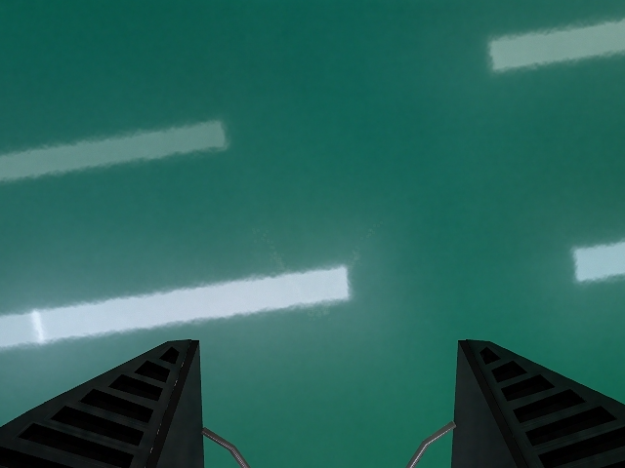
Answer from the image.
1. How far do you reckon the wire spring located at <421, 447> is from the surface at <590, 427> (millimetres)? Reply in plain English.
Around 29 mm.
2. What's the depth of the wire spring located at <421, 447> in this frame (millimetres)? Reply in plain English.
Close to 115 mm.
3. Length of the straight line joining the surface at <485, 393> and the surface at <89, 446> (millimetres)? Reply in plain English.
About 47 mm apart.
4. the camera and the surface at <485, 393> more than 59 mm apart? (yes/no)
Yes
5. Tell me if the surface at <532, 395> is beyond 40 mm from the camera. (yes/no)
Yes
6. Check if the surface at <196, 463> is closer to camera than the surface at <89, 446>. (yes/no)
No
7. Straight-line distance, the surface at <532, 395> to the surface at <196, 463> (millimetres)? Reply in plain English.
Approximately 46 mm.
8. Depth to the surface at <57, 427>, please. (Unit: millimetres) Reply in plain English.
Its depth is about 90 mm.
